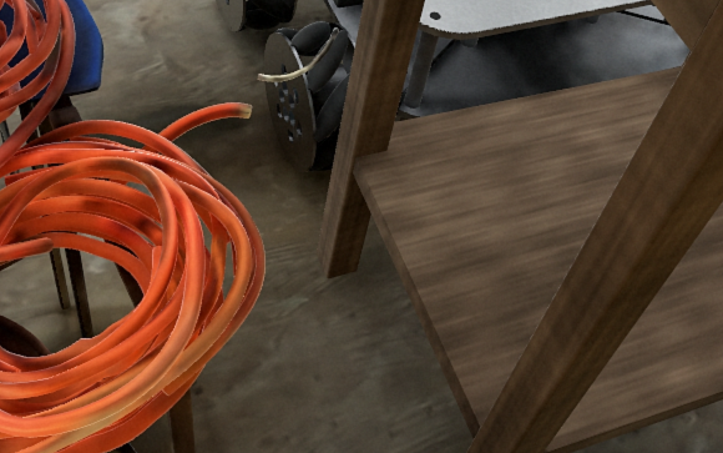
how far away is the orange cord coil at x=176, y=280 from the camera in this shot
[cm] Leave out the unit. 43.5
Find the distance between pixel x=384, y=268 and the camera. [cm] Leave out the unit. 117.1
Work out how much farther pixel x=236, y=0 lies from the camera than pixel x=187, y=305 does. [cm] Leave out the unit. 90.3
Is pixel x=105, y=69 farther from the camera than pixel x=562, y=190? yes
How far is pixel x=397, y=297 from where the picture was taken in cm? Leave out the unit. 115.0
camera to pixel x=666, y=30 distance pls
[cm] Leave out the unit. 127.7
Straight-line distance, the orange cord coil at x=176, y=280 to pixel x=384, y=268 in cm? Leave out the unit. 74.5
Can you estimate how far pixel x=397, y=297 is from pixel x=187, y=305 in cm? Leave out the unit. 78.5
